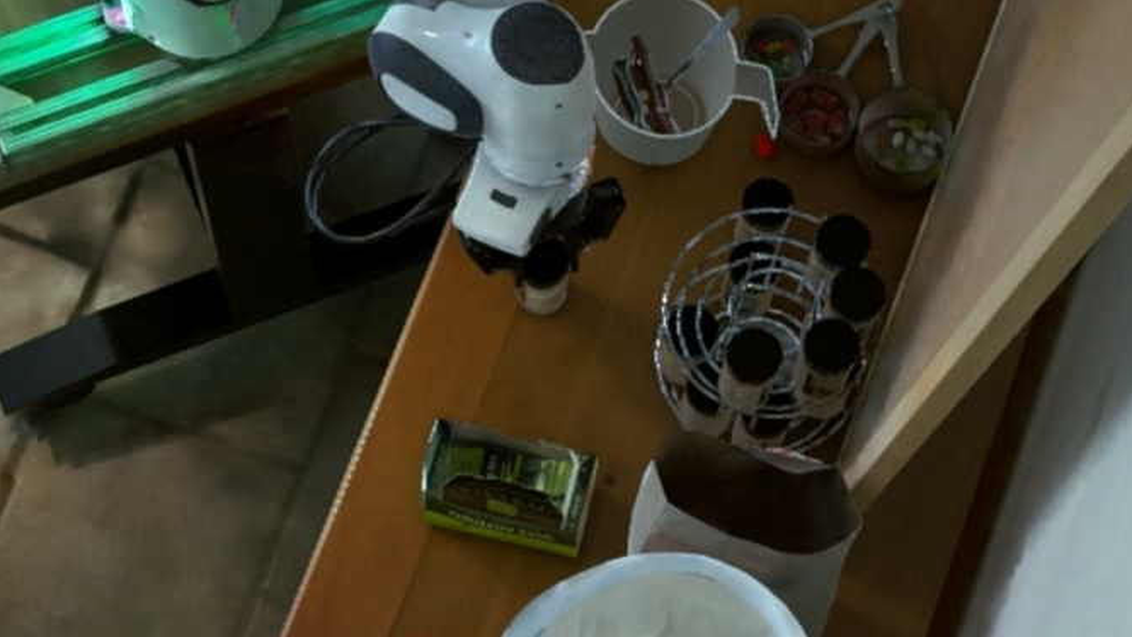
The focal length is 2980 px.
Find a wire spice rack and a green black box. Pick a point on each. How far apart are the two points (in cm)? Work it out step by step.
Wire spice rack: pixel (782, 329), depth ~ 257.7 cm
Green black box: pixel (557, 487), depth ~ 248.5 cm
Offset across the image ~ 23.5 cm
Depth offset = 257.7 - 248.5 = 9.2 cm
Distance = sqrt(offset across the image**2 + depth offset**2) = sqrt(23.5**2 + 9.2**2) = 25.2 cm
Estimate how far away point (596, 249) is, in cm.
259.7
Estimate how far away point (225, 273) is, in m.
3.193
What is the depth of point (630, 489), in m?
2.536
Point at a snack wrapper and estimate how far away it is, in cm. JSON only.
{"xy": [637, 75], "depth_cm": 256.3}
